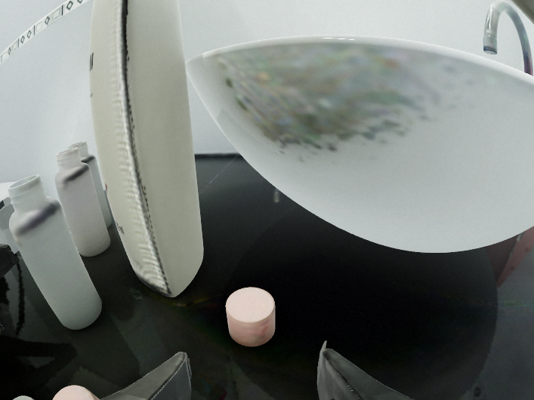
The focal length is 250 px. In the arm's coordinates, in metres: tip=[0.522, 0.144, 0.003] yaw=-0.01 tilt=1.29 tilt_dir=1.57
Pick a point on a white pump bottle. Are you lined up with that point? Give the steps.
White pump bottle: at (156, 223)
Where the gripper would land if it went straight down: (256, 391)
Gap right in the image ≈ -0.049 m
Gap up in the image ≈ 0.059 m
Image right, in the arm's axes = (cos(yaw), sin(yaw)) = (cos(-0.01), sin(-0.01)) = (1.000, -0.010)
Image up, in the arm's axes = (-sin(yaw), cos(yaw)) = (0.010, 1.000)
Move = gap right × image right + gap up × image up = -0.049 × (1.000, -0.010) + 0.059 × (0.010, 1.000) = (-0.048, 0.059) m
Target = tip + move = (0.522, 0.144) + (-0.048, 0.059) = (0.474, 0.203) m
Length of the move = √((-0.048)² + 0.059²) = 0.076 m
Lined up (within 0.02 m)? 0.076 ≥ 0.02, so no
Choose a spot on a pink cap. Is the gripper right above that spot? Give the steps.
Pink cap: at (253, 321)
Where the gripper would land if it went straight down: (256, 391)
Gap right in the image ≈ -0.001 m
Gap up in the image ≈ 0.025 m
Image right, in the arm's axes = (cos(yaw), sin(yaw)) = (cos(-0.01), sin(-0.01)) = (1.000, -0.010)
Image up, in the arm's axes = (-sin(yaw), cos(yaw)) = (0.010, 1.000)
Move = gap right × image right + gap up × image up = -0.001 × (1.000, -0.010) + 0.025 × (0.010, 1.000) = (-0.001, 0.025) m
Target = tip + move = (0.522, 0.144) + (-0.001, 0.025) = (0.521, 0.169) m
Length of the move = √((-0.001)² + 0.025²) = 0.025 m
Lined up (within 0.02 m)? 0.025 ≥ 0.02, so no
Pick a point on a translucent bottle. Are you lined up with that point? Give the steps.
Translucent bottle: at (44, 263)
Where the gripper would land if it went straight down: (256, 391)
Gap right in the image ≈ -0.101 m
Gap up in the image ≈ 0.023 m
Image right, in the arm's axes = (cos(yaw), sin(yaw)) = (cos(-0.01), sin(-0.01)) = (1.000, -0.010)
Image up, in the arm's axes = (-sin(yaw), cos(yaw)) = (0.010, 1.000)
Move = gap right × image right + gap up × image up = -0.101 × (1.000, -0.010) + 0.023 × (0.010, 1.000) = (-0.101, 0.024) m
Target = tip + move = (0.522, 0.144) + (-0.101, 0.024) = (0.421, 0.168) m
Length of the move = √((-0.101)² + 0.024²) = 0.104 m
Lined up (within 0.02 m)? 0.104 ≥ 0.02, so no
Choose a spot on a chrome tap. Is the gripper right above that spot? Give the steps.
Chrome tap: at (486, 50)
Where the gripper would land if it went straight down: (256, 391)
Gap right in the image ≈ 0.265 m
Gap up in the image ≈ 0.179 m
Image right, in the arm's axes = (cos(yaw), sin(yaw)) = (cos(-0.01), sin(-0.01)) = (1.000, -0.010)
Image up, in the arm's axes = (-sin(yaw), cos(yaw)) = (0.010, 1.000)
Move = gap right × image right + gap up × image up = 0.265 × (1.000, -0.010) + 0.179 × (0.010, 1.000) = (0.267, 0.176) m
Target = tip + move = (0.522, 0.144) + (0.267, 0.176) = (0.789, 0.320) m
Length of the move = √(0.267² + 0.176²) = 0.320 m
Lined up (within 0.02 m)? 0.320 ≥ 0.02, so no
